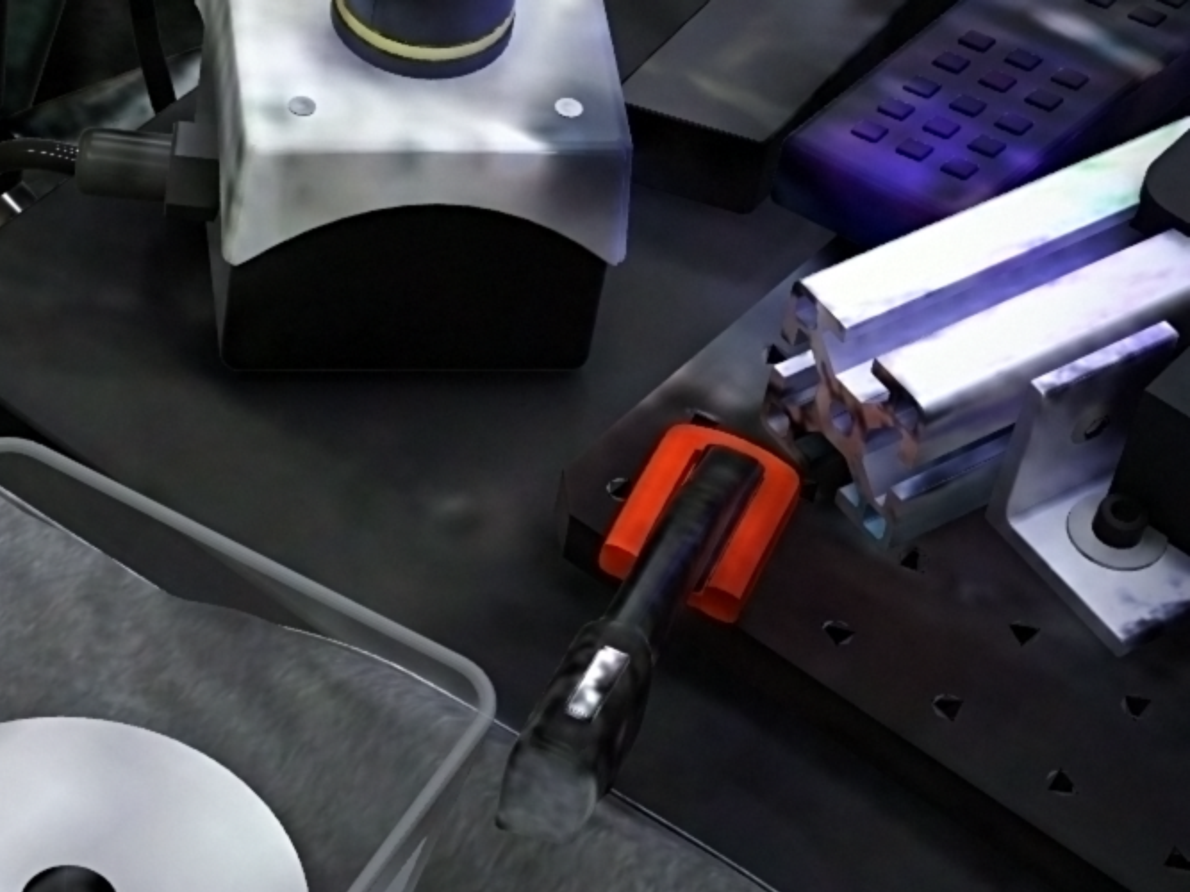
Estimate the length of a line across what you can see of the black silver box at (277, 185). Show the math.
True size ≈ 11.3 cm
Edges: (74, 185), (629, 185)
Apparent size = 629 - 74 = 555 px
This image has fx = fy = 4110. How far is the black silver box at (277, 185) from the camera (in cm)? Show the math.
Depth = focal length * true size / apparent size = 4110 * 11.3 / 555 = 83.7 cm
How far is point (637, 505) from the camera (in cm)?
77.8
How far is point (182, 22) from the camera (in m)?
1.990
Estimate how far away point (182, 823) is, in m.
0.697
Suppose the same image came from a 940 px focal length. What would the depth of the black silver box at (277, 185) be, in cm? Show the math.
Depth = focal length * true size / apparent size = 940 * 11.3 / 555 = 19.1 cm
